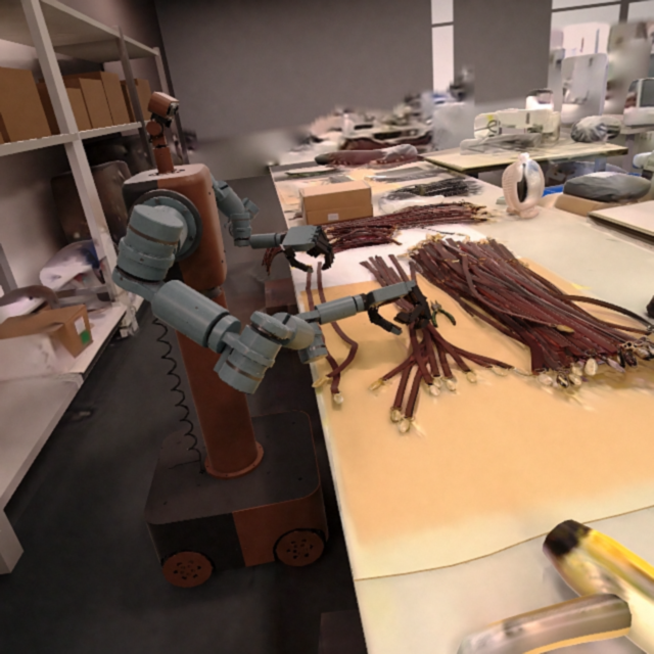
The depth of the brown cardboard box at (48, 337) is 2.43 m.
The small fan at (529, 186) lies at a distance from the long strap at (422, 368) of about 1.38 m.
Looking at the long strap at (422, 368) and the small fan at (529, 186), the one further back is the small fan.
The distance from the camera to the surface at (243, 523) exceeds that to the surface at (184, 272) by 0.20 m.
Between the surface at (289, 462) and the surface at (395, 209), the one closer to the camera is the surface at (289, 462).
The surface at (451, 297) is at a depth of 1.50 m.
Looking at the surface at (371, 473) and the surface at (349, 241), what sits nearer the lens is the surface at (371, 473).
A string stretched from the surface at (371, 473) to the surface at (184, 272) would measure 0.71 m.
